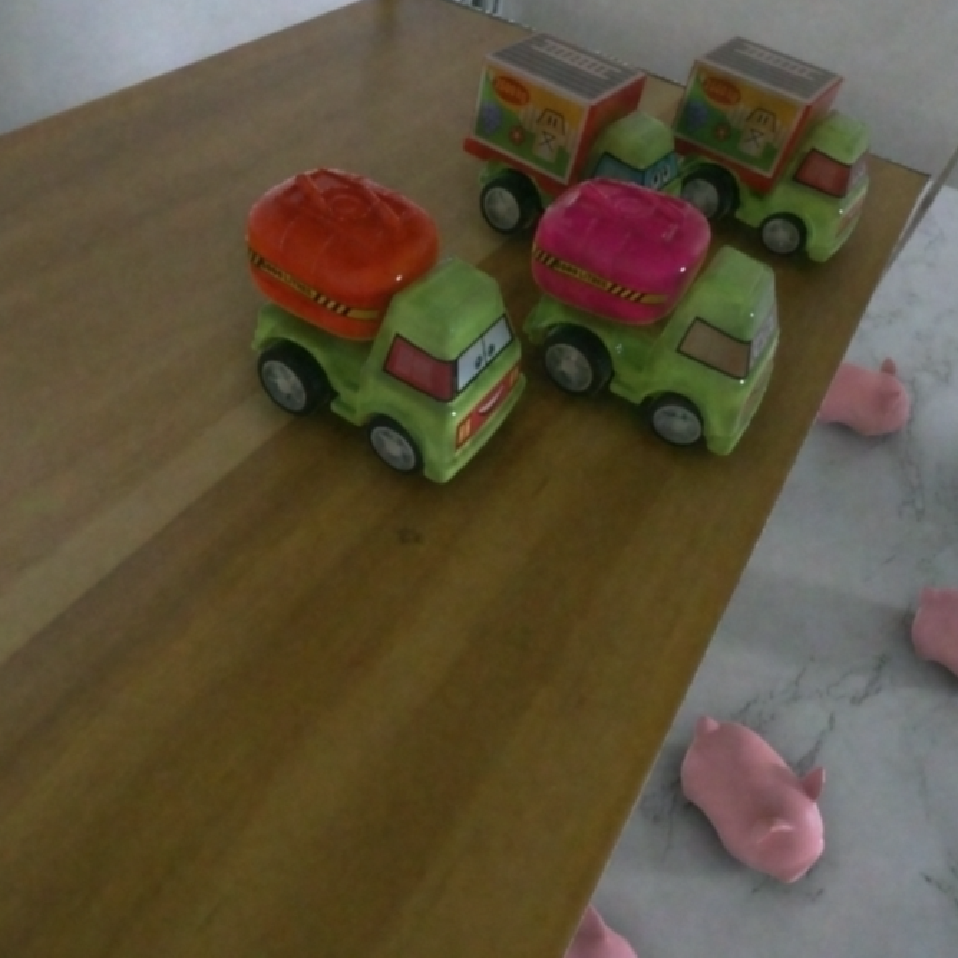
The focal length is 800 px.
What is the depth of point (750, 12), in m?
0.670
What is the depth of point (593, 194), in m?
0.142
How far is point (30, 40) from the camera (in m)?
0.424
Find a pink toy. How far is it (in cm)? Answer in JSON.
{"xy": [858, 389], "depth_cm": 38.5}
